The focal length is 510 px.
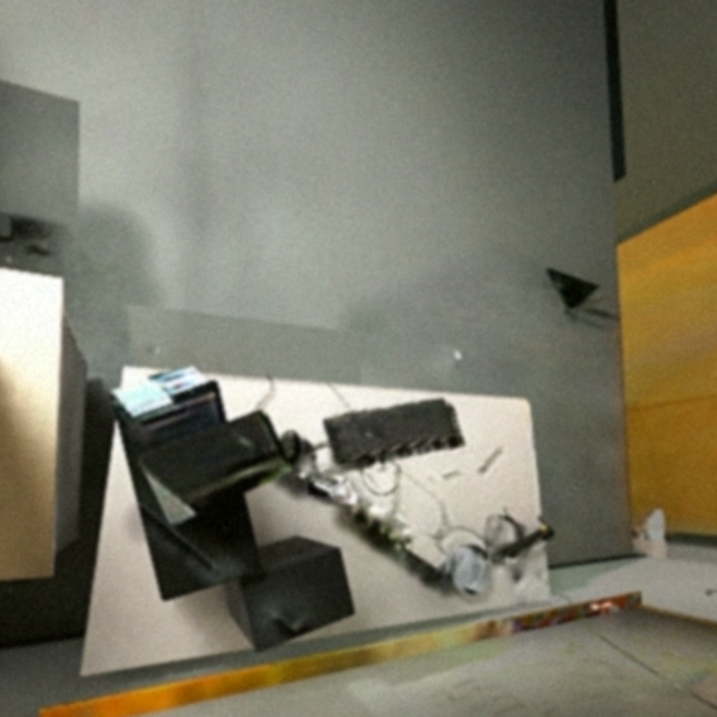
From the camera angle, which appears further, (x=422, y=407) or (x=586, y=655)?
(x=422, y=407)

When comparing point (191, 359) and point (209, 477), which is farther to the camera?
point (191, 359)

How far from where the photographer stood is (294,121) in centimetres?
263.4

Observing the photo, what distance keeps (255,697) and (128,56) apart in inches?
94.69

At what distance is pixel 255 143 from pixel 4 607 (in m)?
2.05

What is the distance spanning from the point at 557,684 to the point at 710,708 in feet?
1.03

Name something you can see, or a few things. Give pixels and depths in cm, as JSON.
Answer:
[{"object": "keyboard", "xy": [424, 422], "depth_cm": 167.2}, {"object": "box", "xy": [200, 468], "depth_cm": 91.7}]

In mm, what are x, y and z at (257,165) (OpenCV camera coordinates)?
(-386, -782, 2513)

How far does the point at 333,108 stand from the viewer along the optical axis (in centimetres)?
273.0

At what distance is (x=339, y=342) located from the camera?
8.024 feet

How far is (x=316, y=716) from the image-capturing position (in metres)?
0.97

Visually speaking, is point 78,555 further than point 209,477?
Yes

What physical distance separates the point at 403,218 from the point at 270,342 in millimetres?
964

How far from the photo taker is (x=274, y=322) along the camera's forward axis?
2360 mm

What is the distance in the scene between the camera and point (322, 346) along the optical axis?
2.41 meters

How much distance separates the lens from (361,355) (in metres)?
2.47

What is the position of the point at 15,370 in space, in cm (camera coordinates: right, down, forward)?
(-69.0, 5.2, 119.4)

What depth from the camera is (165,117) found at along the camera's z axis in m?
2.41
